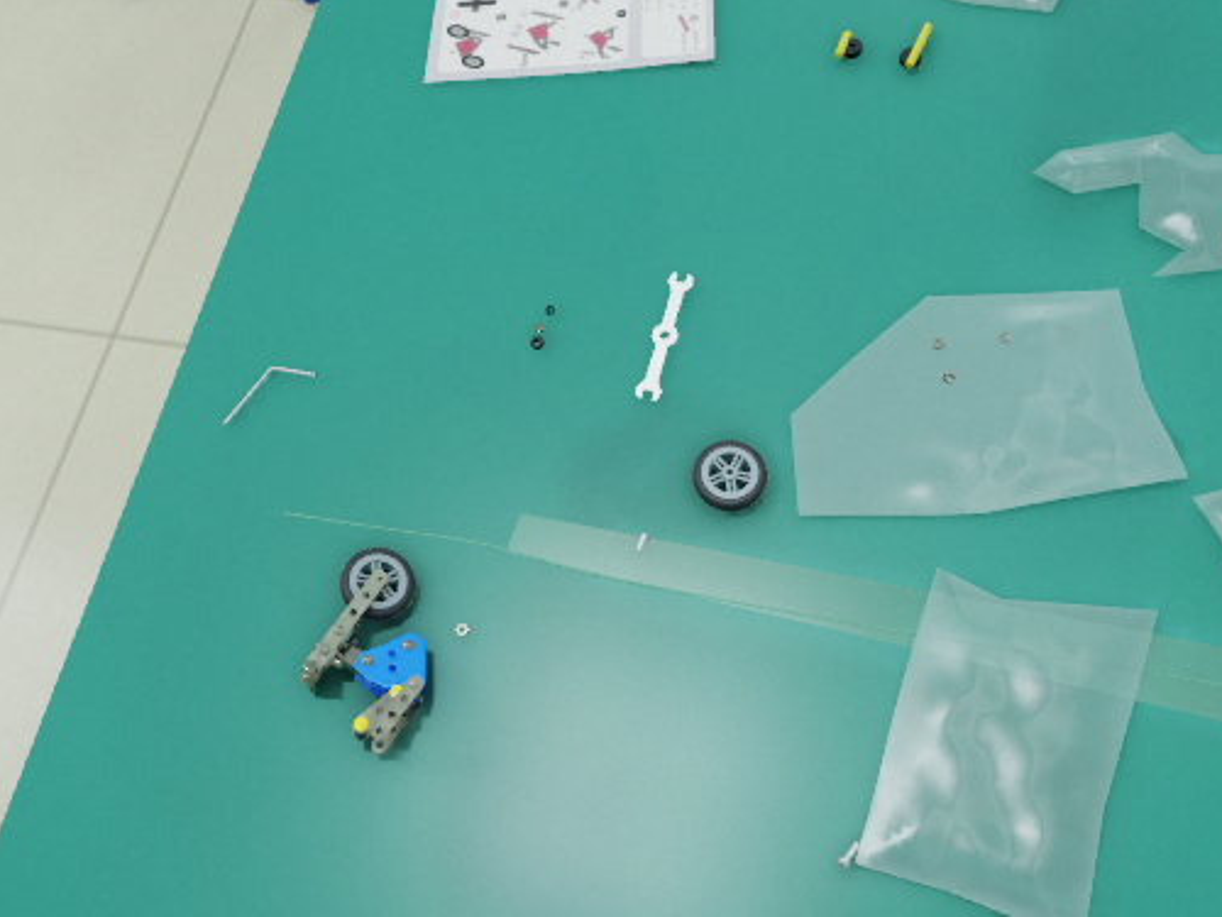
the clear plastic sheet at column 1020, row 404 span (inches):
7
